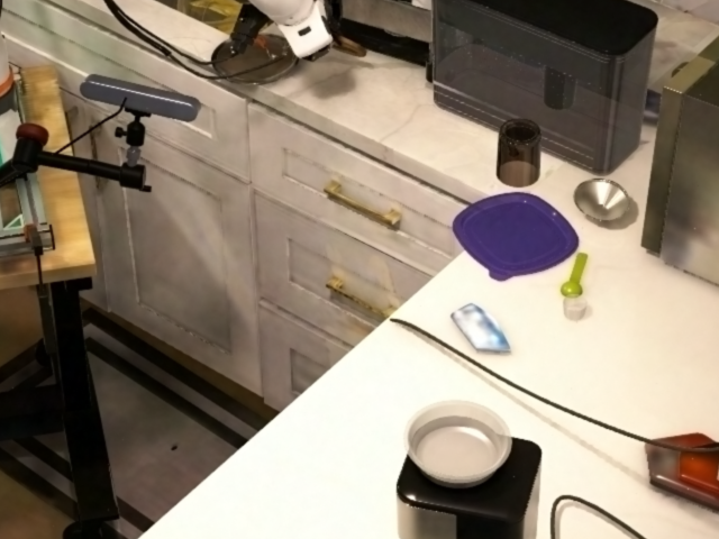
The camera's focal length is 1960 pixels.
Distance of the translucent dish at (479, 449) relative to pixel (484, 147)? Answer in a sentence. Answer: I get 0.96 meters.
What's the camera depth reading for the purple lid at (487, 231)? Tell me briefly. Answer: 3.09 meters from the camera.
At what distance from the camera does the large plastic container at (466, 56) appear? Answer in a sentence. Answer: I'd estimate 3.22 meters.
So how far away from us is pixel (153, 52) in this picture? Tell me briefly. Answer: Approximately 3.57 meters.
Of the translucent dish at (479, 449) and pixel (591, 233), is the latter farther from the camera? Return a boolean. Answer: true
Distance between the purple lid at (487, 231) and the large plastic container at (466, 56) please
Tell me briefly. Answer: Around 0.32 meters.
